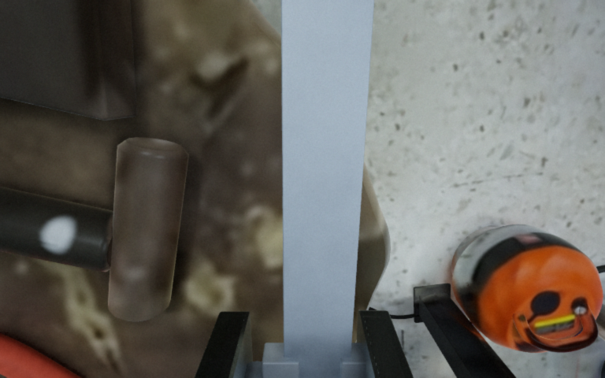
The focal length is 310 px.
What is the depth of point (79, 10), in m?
0.081
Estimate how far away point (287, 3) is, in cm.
5.3
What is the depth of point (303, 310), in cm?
7.0
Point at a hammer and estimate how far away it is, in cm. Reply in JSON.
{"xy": [45, 229], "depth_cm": 9.8}
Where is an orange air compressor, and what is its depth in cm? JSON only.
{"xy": [512, 287], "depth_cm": 43.1}
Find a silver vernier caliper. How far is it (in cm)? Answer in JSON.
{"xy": [327, 291], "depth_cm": 6.8}
